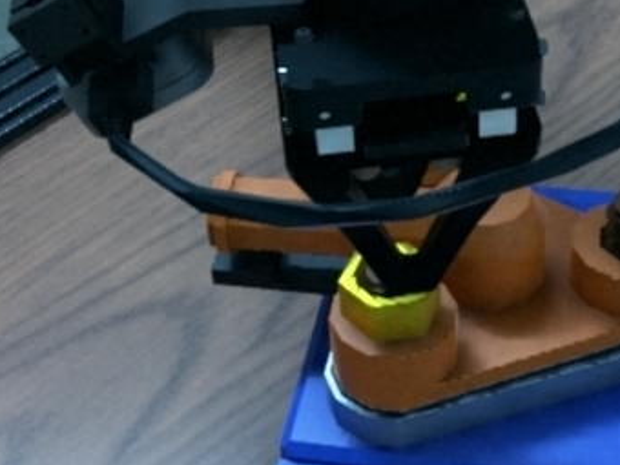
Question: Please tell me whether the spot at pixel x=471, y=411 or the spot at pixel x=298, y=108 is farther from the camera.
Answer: The spot at pixel x=471, y=411

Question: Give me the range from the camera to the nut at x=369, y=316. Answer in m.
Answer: 0.450 m

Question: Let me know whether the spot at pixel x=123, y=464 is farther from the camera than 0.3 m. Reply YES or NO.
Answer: YES

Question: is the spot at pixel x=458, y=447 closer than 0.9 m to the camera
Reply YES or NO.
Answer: YES

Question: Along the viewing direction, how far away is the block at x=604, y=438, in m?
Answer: 0.477 m

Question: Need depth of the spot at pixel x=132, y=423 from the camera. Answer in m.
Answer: 0.572 m

